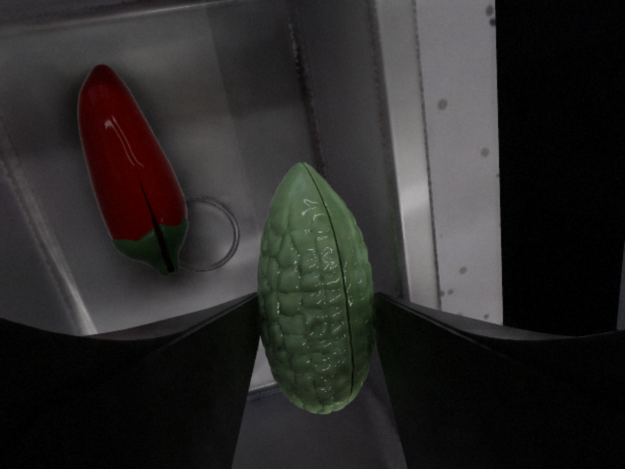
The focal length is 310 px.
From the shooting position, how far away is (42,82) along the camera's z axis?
13.2cm

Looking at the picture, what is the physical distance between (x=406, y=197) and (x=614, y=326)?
0.48m

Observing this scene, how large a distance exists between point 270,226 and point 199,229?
7.4 cm

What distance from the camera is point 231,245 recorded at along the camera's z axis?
0.530ft

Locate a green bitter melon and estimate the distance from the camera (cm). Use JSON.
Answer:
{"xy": [310, 277], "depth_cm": 9.1}

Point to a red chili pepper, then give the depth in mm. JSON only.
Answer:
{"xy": [109, 123], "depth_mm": 116}

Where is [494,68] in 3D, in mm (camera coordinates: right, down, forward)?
(57, -52, 96)

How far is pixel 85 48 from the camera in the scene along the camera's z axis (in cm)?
13.2

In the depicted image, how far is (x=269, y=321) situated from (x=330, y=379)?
0.089 feet

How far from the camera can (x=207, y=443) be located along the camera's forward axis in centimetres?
6.3

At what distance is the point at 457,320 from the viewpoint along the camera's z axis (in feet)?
0.20

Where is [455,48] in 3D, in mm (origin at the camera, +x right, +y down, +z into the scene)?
(43, -56, 92)

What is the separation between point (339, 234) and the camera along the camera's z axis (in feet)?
0.30

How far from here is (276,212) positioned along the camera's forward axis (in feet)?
0.31

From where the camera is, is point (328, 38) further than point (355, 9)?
Yes

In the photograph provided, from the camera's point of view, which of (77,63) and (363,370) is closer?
(363,370)

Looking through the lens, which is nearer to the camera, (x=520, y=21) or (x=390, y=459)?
(x=390, y=459)

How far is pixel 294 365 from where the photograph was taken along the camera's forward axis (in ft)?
0.32

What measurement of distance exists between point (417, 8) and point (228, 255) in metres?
0.13
